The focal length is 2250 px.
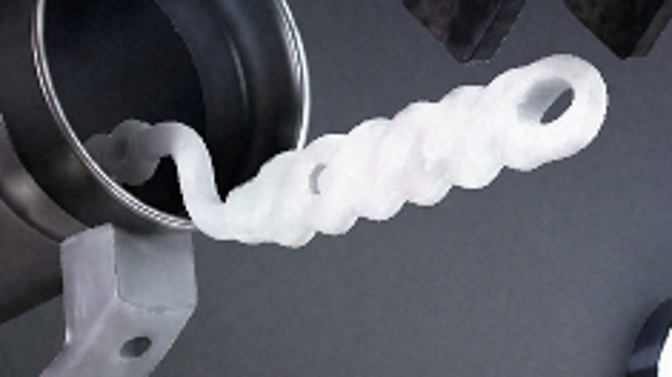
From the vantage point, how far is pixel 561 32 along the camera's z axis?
101.6cm

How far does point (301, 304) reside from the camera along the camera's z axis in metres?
0.866

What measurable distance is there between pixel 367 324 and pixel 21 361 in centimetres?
16.6

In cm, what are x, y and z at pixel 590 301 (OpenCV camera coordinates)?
(11.2, 5.0, 98.2)

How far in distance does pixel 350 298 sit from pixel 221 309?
6.7 cm

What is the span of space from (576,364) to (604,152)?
4.18 inches

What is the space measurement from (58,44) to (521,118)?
0.207m

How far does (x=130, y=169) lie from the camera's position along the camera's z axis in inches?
21.54

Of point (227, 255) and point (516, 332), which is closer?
point (227, 255)

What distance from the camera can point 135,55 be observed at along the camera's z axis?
0.611 m

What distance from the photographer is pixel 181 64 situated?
1.966ft

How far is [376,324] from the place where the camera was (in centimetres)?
89.0

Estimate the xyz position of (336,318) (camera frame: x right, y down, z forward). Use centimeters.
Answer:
(0.0, 5.1, 87.6)

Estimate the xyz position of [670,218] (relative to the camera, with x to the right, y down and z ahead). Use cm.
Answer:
(15.5, 1.4, 103.5)

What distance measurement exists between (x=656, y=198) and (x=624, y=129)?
0.035 meters

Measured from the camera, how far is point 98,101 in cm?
63.0

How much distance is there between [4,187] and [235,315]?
1.019 feet

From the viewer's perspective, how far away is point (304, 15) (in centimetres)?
90.7

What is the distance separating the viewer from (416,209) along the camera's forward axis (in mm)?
922
